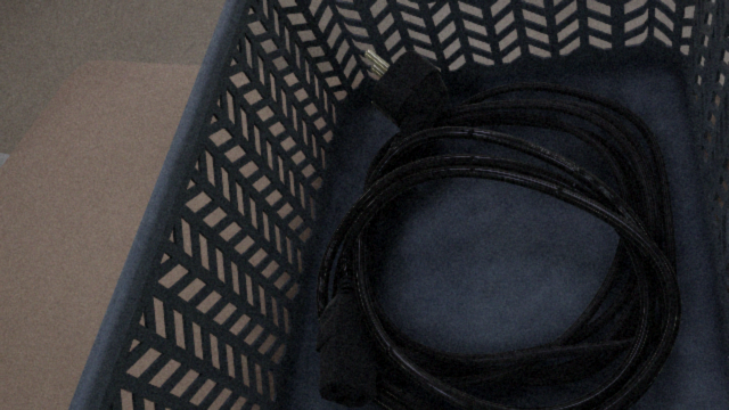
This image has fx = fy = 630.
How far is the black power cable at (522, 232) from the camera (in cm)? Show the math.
Physical size ≈ 14.5 cm
Edge pixels: (336, 228), (651, 236)
Apparent size = √((651 − 336)² + (236 − 228)²) = 315 px
Distance = focal length × physical size / apparent size = 630 × 14.5 / 315 = 29.0 cm
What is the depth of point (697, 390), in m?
0.265
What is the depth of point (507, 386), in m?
0.292
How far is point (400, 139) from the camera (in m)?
0.339
